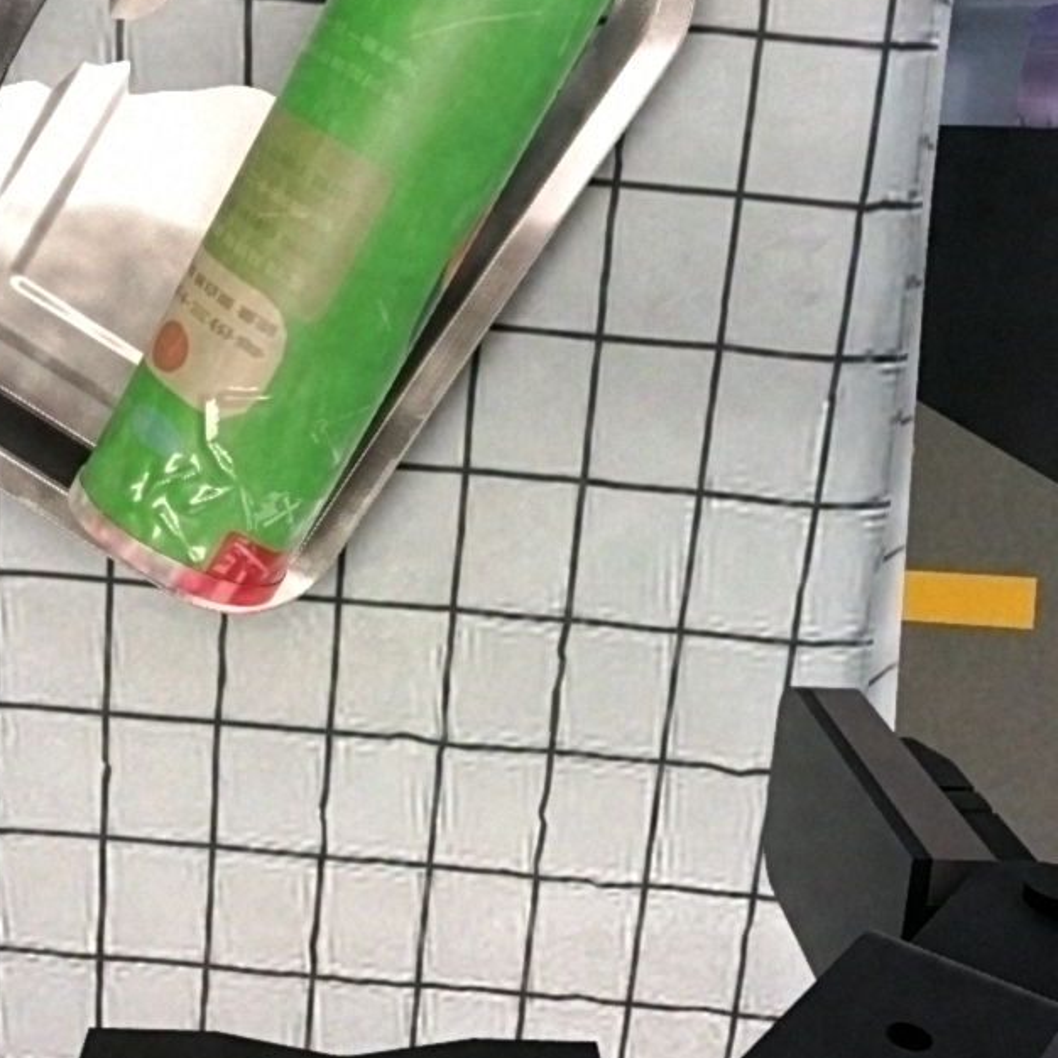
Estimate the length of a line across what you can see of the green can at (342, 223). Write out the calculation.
Physical size ≈ 6.5 cm
Edges: (240, 165), (447, 284)
Size in the image = sqrt((447 - 240)^2 + (284 - 165)^2) = 239 px
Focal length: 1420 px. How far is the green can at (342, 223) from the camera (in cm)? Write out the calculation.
Depth = focal length * physical size / size in the image = 1420 * 6.5 / 239 = 38.6 cm
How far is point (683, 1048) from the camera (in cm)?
50.8
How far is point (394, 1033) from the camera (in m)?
0.508
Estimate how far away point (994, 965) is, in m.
0.093
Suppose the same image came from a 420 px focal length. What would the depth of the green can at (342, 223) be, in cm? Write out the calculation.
Depth = focal length * physical size / size in the image = 420 * 6.5 / 239 = 11.4 cm
